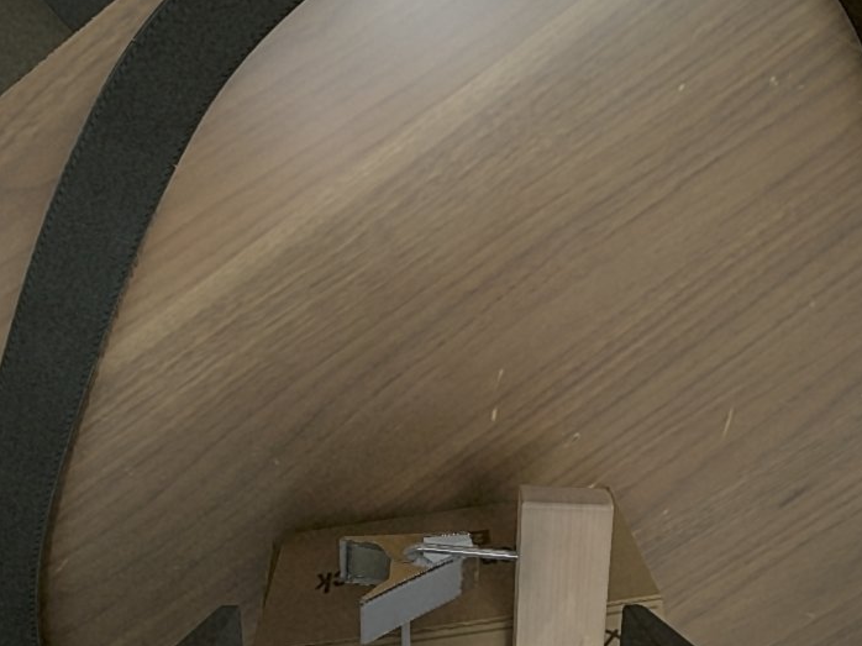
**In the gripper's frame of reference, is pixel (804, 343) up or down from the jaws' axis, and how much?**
The TCP, moving up or down in the gripper frame to center on pixel (804, 343), needs to go 1.8 centimeters down.

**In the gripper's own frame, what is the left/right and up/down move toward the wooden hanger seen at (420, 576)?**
It's 0.1 centimeters to the left and 6.4 centimeters down in the gripper's frame.

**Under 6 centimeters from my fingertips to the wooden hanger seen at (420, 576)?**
no

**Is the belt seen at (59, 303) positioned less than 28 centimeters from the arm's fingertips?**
yes

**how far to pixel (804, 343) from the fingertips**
22.7 centimeters.

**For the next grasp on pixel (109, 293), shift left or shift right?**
Confirmed: left.

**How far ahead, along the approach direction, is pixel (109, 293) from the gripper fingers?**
15.9 centimeters or so.

